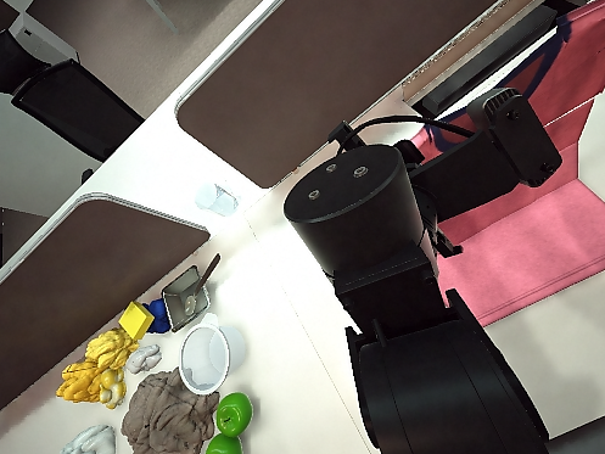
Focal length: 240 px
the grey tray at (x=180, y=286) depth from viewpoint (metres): 0.699
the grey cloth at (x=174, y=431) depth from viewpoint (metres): 0.542
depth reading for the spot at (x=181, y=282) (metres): 0.692
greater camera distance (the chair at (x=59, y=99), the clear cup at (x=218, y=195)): chair
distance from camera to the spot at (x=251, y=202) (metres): 0.702
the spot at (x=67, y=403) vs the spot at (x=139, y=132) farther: spot at (x=139, y=132)
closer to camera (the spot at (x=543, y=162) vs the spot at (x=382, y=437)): spot at (x=382, y=437)
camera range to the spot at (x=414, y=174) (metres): 0.182
